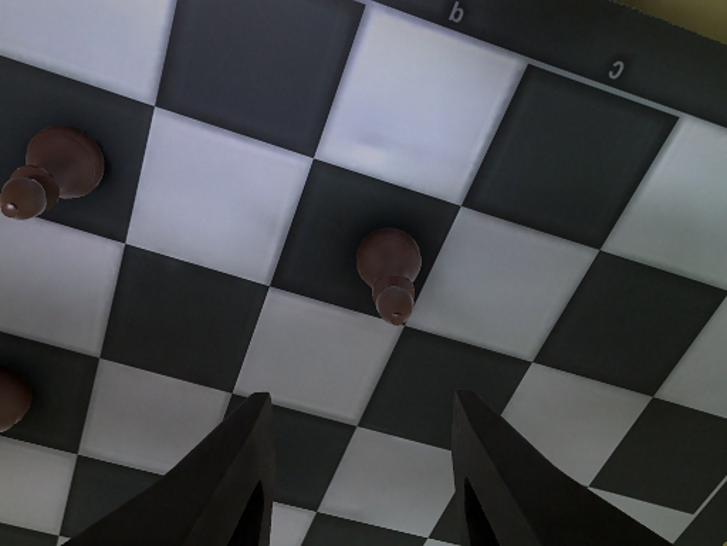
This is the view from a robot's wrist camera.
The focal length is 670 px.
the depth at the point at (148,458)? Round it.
0.20 meters.
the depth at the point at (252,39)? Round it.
0.14 meters.
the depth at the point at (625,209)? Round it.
0.16 meters.
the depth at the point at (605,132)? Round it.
0.15 meters.
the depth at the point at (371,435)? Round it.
0.19 meters.
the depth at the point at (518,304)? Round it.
0.17 meters.
